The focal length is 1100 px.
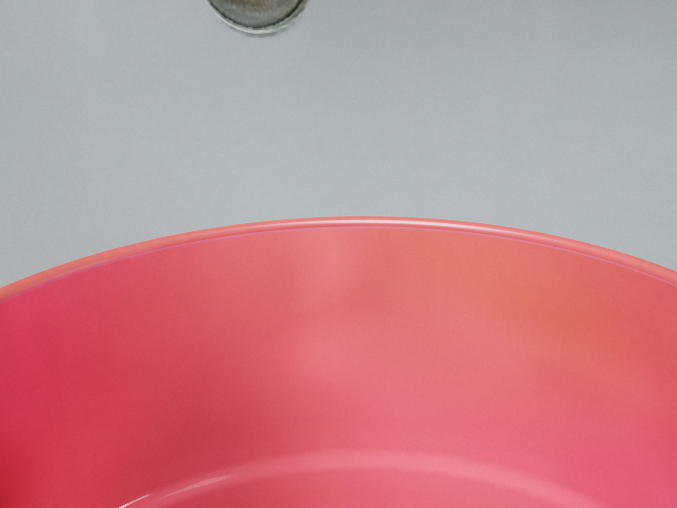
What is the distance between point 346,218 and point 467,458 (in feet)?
0.102

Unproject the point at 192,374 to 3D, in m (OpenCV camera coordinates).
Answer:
(-0.016, 0.013, 0.121)

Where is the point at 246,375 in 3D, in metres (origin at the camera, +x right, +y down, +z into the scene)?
(-0.010, 0.013, 0.123)

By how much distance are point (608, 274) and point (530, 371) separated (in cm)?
1.5

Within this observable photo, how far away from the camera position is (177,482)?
0.124 meters

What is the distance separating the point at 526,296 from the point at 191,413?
3.9 centimetres

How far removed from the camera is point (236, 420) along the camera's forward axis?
0.125 metres

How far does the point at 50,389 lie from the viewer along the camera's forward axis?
0.364ft

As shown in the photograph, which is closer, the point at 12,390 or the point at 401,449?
the point at 12,390

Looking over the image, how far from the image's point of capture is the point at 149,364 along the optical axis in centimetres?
11.8

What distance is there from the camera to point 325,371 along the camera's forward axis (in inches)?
4.91

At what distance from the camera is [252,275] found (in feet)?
0.392

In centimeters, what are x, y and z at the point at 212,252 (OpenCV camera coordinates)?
(-1.3, 0.0, 11.7)

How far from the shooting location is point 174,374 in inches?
4.72

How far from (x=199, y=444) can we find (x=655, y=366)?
1.98 inches

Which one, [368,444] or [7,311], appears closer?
[7,311]

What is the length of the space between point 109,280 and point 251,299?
0.016 meters

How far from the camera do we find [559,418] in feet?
0.387

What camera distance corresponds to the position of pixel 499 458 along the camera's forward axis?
4.88 inches
